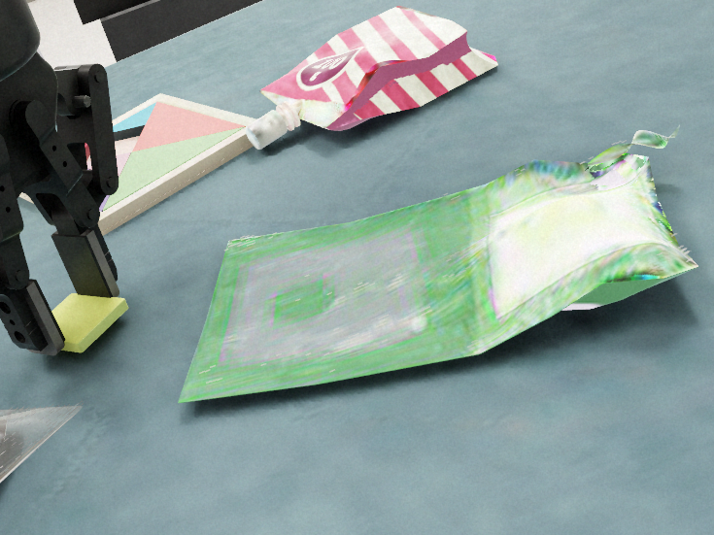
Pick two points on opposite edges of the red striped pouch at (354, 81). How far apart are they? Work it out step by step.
True size ≈ 11.1 cm
Edge pixels: (281, 116), (465, 29)
Size in the image = √((465 − 281)² + (116 − 29)²) = 204 px
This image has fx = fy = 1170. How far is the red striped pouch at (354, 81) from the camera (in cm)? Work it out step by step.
Depth = focal length × true size / size in the image = 1170 × 11.1 / 204 = 63.7 cm
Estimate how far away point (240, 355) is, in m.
0.486
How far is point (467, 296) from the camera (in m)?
0.468
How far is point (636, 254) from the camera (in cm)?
42.2
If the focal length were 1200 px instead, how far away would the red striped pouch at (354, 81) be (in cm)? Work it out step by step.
Depth = focal length × true size / size in the image = 1200 × 11.1 / 204 = 65.3 cm
